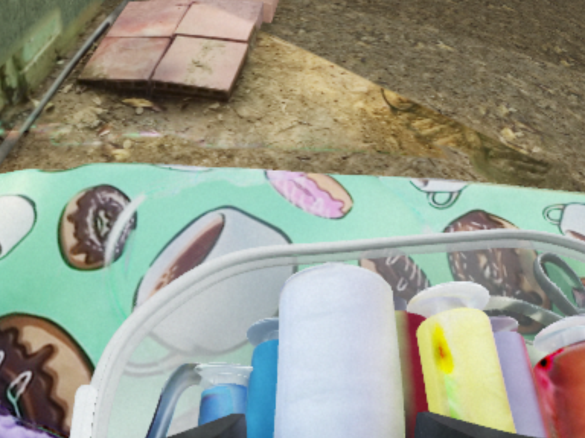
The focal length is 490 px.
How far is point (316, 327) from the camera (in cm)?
10.5
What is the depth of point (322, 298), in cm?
10.9
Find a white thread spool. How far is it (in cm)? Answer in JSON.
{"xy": [358, 411], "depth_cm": 9.4}
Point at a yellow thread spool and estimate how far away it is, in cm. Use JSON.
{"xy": [469, 338], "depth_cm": 11.4}
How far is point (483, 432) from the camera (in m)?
0.065
